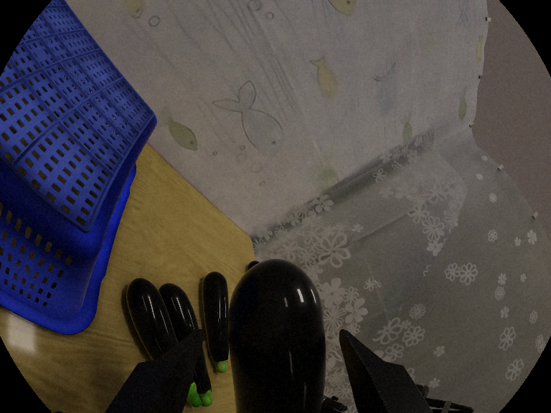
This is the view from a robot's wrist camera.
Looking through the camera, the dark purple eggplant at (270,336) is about 6.1 centimetres away.
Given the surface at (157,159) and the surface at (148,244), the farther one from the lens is the surface at (157,159).
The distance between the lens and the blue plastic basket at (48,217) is 6.2 centimetres.
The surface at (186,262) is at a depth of 30.8 centimetres.
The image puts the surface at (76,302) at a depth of 9.3 centimetres.
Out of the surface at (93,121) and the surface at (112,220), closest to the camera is the surface at (93,121).
